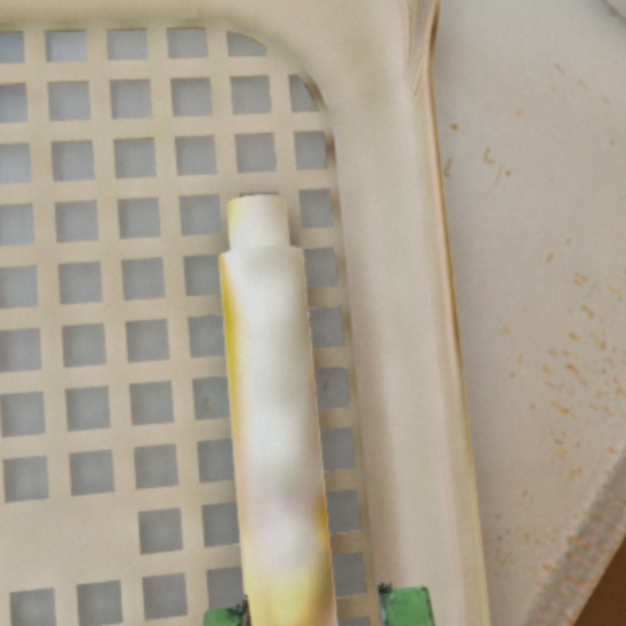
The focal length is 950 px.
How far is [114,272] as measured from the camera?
218 millimetres

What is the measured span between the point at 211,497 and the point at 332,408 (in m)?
0.035

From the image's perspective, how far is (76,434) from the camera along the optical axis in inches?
8.36

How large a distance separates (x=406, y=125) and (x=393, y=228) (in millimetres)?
23

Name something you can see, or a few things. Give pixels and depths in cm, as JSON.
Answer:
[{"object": "cream tray", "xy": [301, 0], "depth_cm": 21.7}]

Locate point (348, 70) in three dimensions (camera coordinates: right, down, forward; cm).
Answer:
(0.8, -5.7, 22.1)

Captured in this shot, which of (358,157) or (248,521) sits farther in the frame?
(358,157)

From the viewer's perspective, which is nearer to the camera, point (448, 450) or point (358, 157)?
point (448, 450)

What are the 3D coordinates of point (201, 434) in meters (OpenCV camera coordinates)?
(-0.026, 0.028, 0.217)

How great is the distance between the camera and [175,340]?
0.218 m

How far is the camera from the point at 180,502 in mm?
215

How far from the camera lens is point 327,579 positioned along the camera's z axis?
0.202 metres

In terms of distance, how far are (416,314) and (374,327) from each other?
1.4 centimetres

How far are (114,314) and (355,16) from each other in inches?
3.41

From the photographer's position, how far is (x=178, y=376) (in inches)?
8.57

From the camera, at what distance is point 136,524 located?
0.213 metres

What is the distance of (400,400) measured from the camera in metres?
0.212
